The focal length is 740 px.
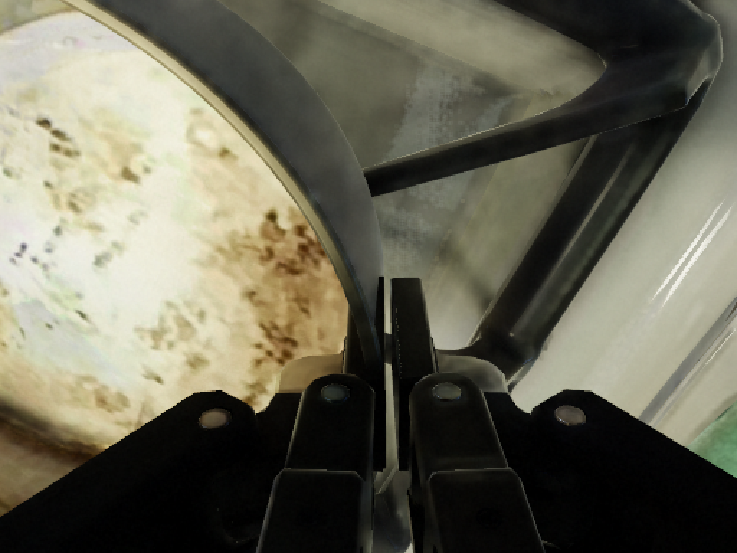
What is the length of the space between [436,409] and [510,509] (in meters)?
0.025

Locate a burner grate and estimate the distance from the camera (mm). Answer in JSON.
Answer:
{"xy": [606, 180], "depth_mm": 211}

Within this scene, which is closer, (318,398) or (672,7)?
(318,398)

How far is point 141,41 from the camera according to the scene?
103mm

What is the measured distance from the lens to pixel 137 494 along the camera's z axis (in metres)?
0.099

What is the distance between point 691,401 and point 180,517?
18.4 cm

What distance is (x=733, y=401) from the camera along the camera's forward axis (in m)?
0.242

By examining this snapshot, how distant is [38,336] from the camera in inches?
8.03

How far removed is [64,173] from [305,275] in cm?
6.3

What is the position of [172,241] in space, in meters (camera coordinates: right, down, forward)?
(-0.049, -0.009, 0.183)

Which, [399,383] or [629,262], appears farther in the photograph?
[629,262]

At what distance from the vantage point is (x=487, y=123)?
242 mm

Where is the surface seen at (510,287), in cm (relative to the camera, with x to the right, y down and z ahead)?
(4.6, 0.3, 23.8)

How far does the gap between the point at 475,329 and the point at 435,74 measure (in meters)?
0.086

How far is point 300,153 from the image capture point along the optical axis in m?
0.125

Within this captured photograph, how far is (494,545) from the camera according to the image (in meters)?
0.085

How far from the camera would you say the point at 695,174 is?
21.6 centimetres

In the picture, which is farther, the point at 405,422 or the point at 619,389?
the point at 619,389
